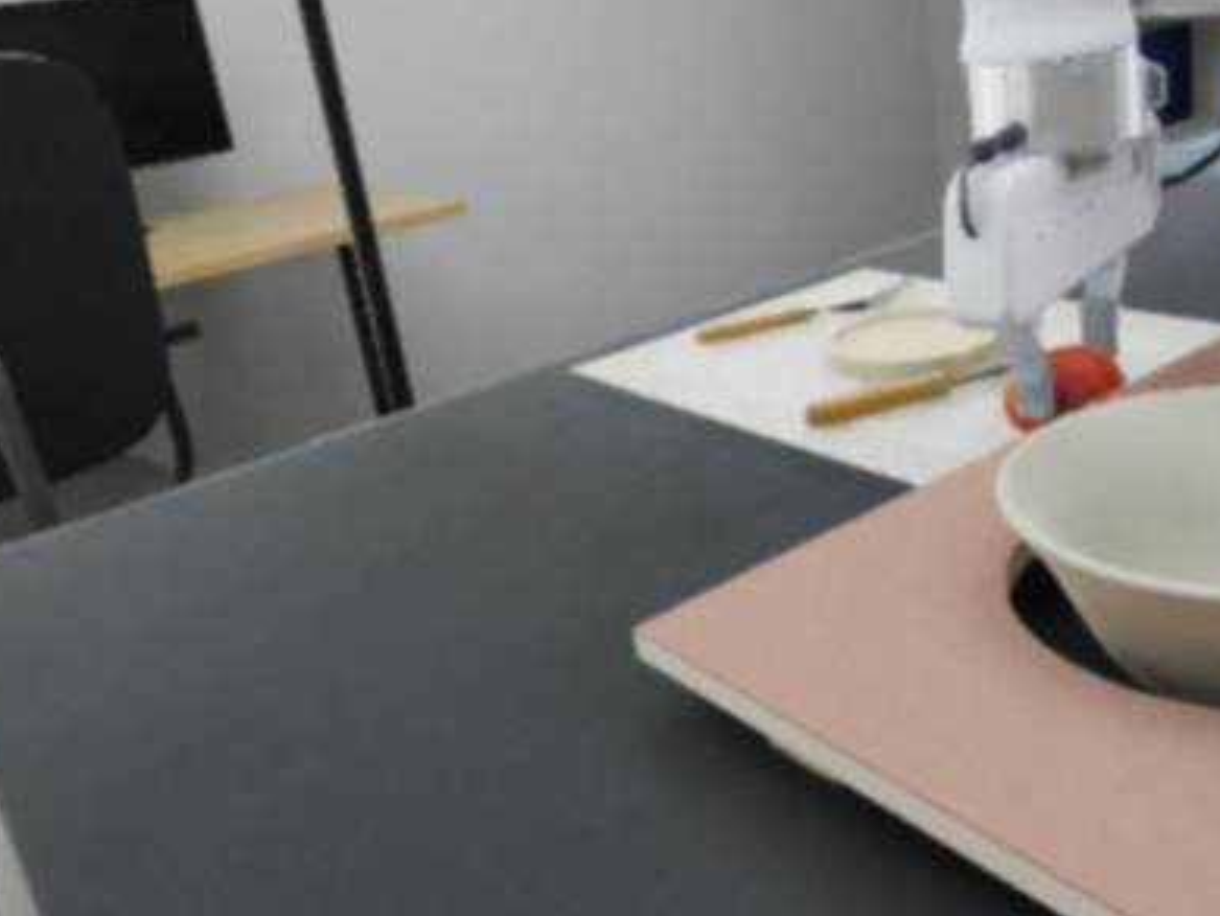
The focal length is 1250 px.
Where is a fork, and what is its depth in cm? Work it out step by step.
Pixel: (785, 318)
Opposite edges: (696, 339), (909, 287)
Span in pixels = √((909 - 696)² + (339 - 287)²) = 219 px
True span ≈ 17.9 cm
Distance from the camera = focal length × true span / span in pixels = 1250 × 17.9 / 219 = 102.2 cm
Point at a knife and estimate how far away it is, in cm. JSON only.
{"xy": [870, 396], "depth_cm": 77.6}
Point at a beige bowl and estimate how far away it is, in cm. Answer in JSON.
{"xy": [1143, 497], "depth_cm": 51.6}
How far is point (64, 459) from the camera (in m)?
1.689
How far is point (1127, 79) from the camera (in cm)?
61.5
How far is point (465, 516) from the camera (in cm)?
72.1
